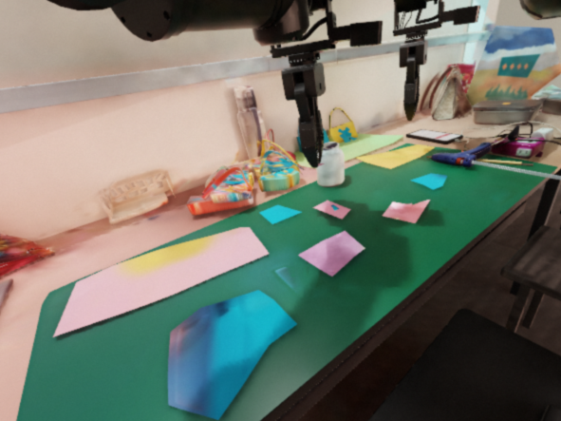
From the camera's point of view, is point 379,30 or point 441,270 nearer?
point 441,270

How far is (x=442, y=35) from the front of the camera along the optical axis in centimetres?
112.4

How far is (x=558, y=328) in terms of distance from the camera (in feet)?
2.942

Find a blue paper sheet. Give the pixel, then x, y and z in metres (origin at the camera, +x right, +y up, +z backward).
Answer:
(204, 362), at (-0.079, -0.165, -0.292)

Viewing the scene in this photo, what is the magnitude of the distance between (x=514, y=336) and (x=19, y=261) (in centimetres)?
116.8

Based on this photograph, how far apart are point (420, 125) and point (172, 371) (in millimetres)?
1099

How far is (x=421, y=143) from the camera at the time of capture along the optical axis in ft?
2.684

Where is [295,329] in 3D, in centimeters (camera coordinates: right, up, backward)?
(2.0, -14.0, -30.6)

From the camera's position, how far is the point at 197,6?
239mm

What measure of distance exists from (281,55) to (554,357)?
0.934 m

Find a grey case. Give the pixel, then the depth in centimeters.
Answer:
(513,114), 80.3 centimeters

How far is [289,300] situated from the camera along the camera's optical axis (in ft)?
1.142

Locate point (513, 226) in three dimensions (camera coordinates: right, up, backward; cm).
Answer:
(141.5, -10.2, -147.1)

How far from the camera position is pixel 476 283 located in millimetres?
1167

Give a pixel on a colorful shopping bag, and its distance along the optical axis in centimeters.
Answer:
[514,62], 91.8 centimeters

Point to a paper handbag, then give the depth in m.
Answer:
[201,205], 0.623 m

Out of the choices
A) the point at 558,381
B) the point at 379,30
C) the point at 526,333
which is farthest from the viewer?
the point at 526,333

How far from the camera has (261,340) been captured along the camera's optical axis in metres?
0.300

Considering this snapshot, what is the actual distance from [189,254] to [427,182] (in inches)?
20.01

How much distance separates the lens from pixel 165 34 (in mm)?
236

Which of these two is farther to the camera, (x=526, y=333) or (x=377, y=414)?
(x=526, y=333)
